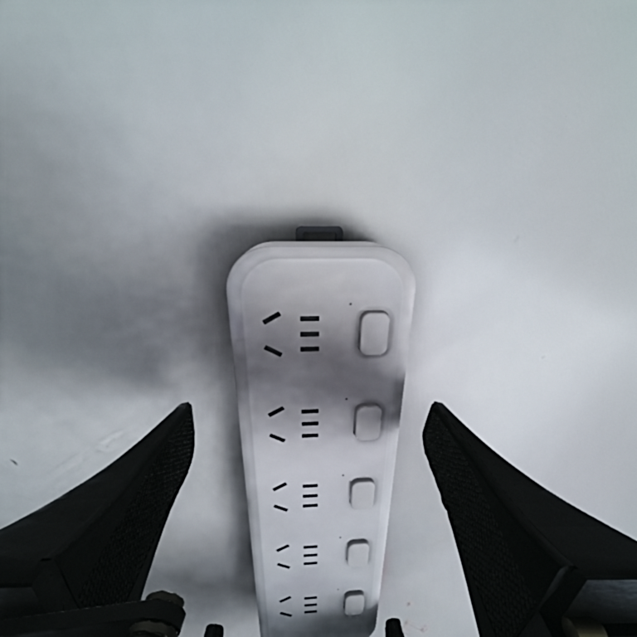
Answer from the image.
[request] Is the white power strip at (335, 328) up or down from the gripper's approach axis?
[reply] up
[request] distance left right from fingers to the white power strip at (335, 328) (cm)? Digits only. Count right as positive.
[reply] 0.8
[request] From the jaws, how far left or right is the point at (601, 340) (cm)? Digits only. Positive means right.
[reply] 15.0
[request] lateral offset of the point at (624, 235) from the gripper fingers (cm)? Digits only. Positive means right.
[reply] 14.3
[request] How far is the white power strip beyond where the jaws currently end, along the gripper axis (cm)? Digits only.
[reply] 0.6
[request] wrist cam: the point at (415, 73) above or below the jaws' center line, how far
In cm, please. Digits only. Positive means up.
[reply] 13.0
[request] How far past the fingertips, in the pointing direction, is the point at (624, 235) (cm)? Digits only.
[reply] 4.5
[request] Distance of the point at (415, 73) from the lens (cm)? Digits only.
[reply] 11.4
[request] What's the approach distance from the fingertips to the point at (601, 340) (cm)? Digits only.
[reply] 4.1
